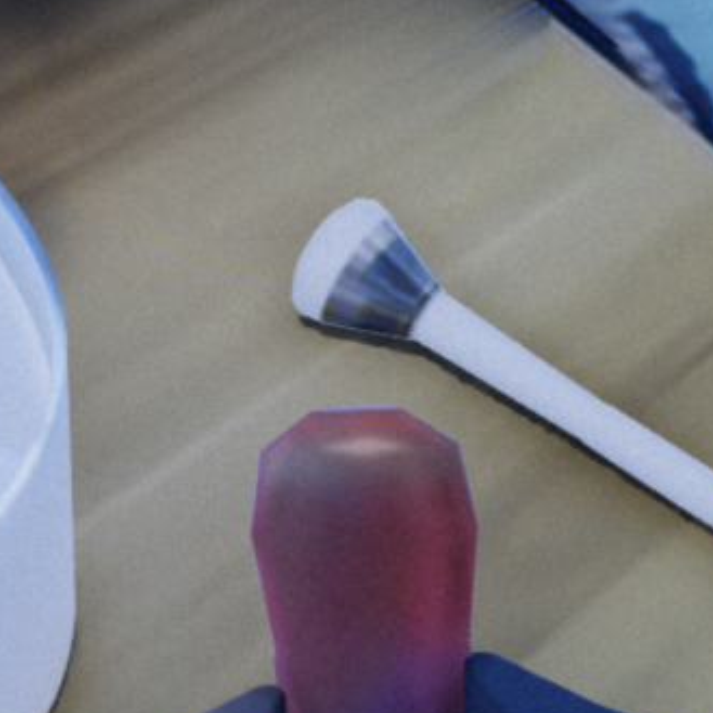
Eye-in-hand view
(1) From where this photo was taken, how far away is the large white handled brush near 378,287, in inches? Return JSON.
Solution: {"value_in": 15.0}
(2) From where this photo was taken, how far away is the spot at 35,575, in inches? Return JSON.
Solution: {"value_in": 11.0}
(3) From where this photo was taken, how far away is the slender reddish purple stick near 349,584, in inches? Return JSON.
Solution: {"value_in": 4.9}
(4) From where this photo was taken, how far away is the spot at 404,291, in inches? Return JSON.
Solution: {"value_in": 15.1}
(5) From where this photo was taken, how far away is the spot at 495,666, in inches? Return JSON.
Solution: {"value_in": 4.7}
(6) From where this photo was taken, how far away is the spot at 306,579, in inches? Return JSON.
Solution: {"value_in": 4.9}
